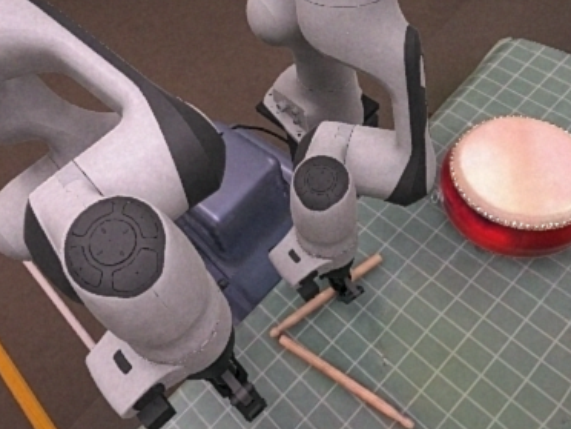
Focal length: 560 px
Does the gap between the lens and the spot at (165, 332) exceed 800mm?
No

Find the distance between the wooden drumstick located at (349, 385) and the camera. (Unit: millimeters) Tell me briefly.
Estimated at 919mm.

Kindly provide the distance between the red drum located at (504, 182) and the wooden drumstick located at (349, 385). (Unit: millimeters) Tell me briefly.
Roughly 400mm.

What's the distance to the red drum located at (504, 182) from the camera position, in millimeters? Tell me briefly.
Maybe 928mm.

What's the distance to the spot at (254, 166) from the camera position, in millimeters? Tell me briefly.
Around 1124mm.

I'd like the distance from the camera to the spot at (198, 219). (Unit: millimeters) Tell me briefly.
Close to 1097mm.

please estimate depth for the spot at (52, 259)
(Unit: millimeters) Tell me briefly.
Roughly 417mm.

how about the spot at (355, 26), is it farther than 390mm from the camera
Yes

